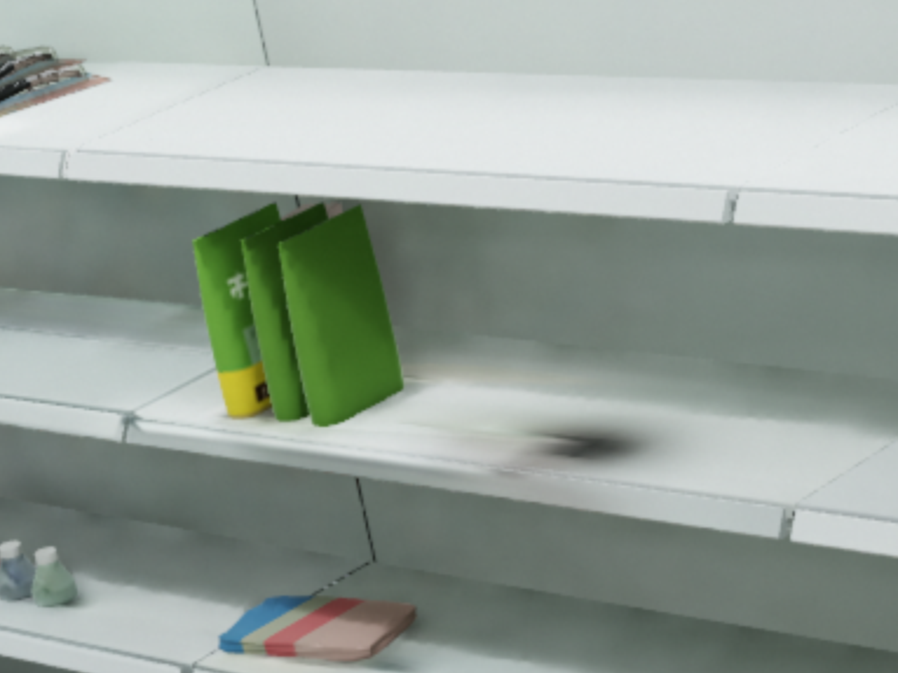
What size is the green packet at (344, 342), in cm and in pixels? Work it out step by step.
True span ≈ 20.1 cm
Opposite edges: (317, 225), (360, 412)
Span in the image = √((360 − 317)² + (412 − 225)²) = 192 px
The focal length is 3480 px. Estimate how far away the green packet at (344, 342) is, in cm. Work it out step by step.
Depth = focal length × true span / span in the image = 3480 × 20.1 / 192 = 364.3 cm
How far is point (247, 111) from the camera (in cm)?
368.3
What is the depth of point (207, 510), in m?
4.226
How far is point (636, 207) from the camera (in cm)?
310.4
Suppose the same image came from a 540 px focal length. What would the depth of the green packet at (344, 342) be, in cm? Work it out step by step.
Depth = focal length × true span / span in the image = 540 × 20.1 / 192 = 56.5 cm
